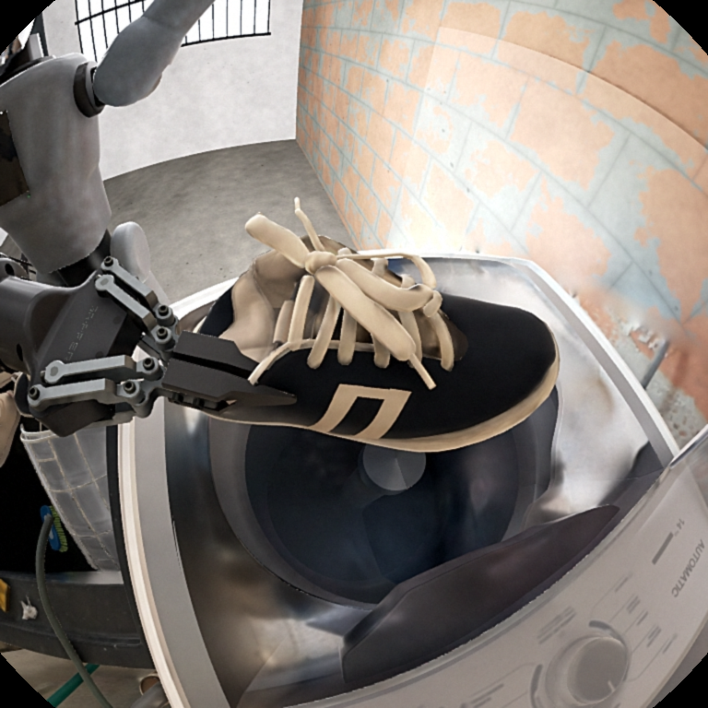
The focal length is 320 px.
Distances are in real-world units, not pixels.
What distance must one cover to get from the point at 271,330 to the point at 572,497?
0.369 m

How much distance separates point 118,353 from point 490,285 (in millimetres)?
447

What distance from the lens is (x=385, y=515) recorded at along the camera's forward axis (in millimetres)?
738

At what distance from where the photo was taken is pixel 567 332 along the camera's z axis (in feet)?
1.201

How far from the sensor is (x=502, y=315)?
18.1 cm

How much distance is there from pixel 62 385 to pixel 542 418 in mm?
493

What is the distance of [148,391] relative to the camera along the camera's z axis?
11.7cm

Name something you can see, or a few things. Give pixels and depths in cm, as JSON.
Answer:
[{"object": "navy blue sneaker", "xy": [335, 330], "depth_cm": 15.8}, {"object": "grey-green hose", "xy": [44, 527], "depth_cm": 22.6}]

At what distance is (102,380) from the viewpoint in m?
0.099

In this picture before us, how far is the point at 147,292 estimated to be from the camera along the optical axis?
126 millimetres

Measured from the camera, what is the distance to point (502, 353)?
0.534 feet

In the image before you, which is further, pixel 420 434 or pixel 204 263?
pixel 204 263

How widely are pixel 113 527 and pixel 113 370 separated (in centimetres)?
32.9

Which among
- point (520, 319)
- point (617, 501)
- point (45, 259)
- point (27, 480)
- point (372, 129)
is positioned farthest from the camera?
point (372, 129)

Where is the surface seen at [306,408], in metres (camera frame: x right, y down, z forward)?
(-0.023, 0.026, 0.151)

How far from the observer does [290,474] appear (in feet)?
2.582

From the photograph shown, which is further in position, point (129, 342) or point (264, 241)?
point (264, 241)

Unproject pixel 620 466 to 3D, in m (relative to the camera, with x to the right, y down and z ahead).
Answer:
(0.337, 0.141, 0.286)
